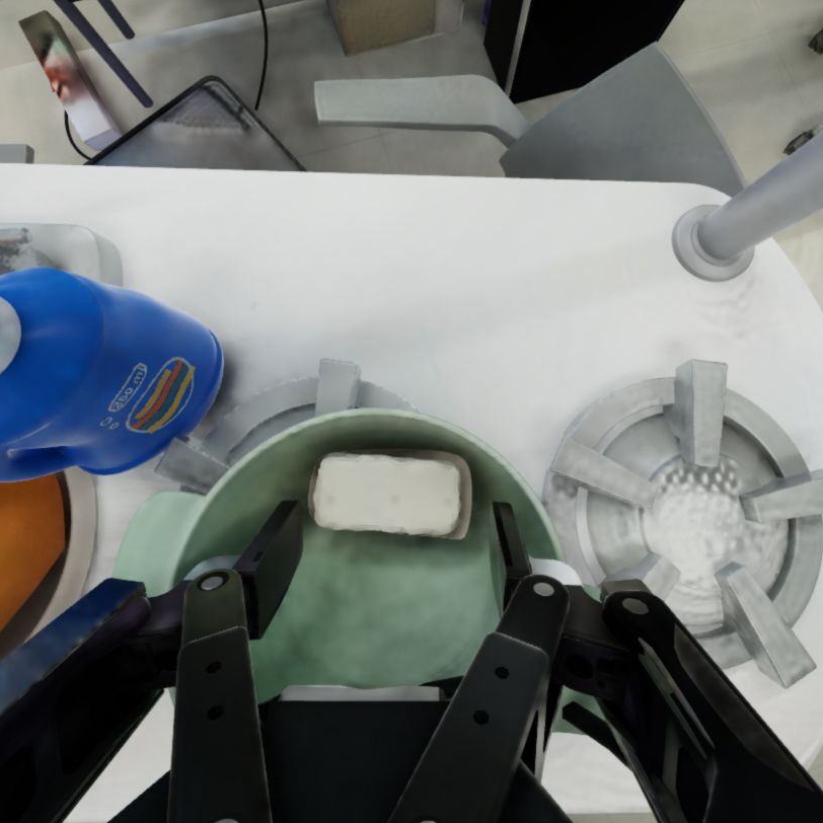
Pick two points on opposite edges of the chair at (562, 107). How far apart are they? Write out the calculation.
True span ≈ 39.5 cm
Edges: (314, 86), (713, 121)
Span in the image = sqrt((713 - 314)^2 + (121 - 86)^2) = 401 px
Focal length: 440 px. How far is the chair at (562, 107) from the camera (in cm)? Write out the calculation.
Distance from the camera = focal length * true span / span in the image = 440 * 39.5 / 401 = 43.3 cm
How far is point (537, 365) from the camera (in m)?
0.225
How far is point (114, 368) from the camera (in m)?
0.139
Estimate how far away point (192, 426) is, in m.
0.200
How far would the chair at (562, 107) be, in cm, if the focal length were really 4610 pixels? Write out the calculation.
Distance from the camera = focal length * true span / span in the image = 4610 * 39.5 / 401 = 454.1 cm
